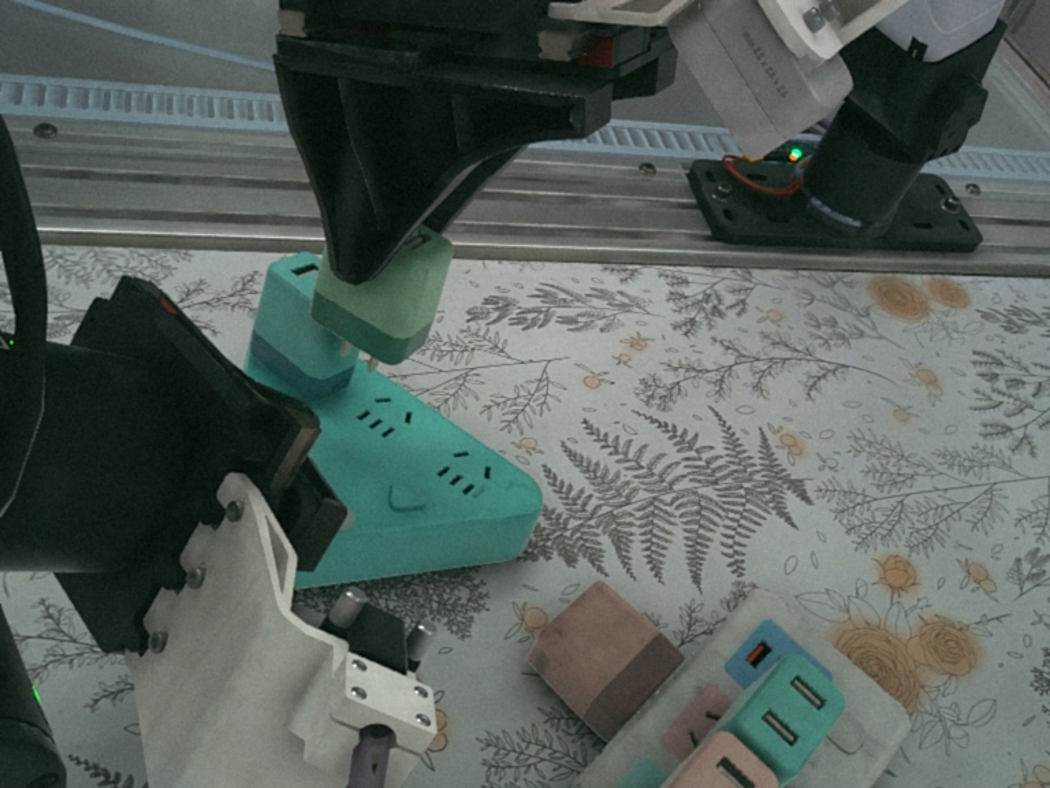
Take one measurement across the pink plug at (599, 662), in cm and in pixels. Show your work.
Physical size ≈ 4.5 cm
Edge pixels: (563, 699), (645, 617)
Size in pixels = √((645 − 563)² + (699 − 617)²) = 116 px
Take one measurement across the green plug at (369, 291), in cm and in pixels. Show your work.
Physical size ≈ 4.4 cm
Edge pixels: (316, 276), (436, 310)
Size in pixels = √((436 − 316)² + (310 − 276)²) = 125 px
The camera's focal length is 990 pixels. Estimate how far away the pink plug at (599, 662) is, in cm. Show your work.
Distance = focal length × physical size / size in pixels = 990 × 4.5 / 116 = 38.4 cm
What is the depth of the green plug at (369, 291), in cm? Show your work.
Distance = focal length × physical size / size in pixels = 990 × 4.4 / 125 = 34.8 cm
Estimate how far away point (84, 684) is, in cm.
35.1
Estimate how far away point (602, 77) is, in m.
0.269
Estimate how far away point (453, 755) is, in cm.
36.5
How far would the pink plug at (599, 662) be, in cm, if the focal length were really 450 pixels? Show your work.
Distance = focal length × physical size / size in pixels = 450 × 4.5 / 116 = 17.5 cm
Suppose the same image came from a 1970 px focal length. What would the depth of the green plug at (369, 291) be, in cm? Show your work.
Distance = focal length × physical size / size in pixels = 1970 × 4.4 / 125 = 69.3 cm
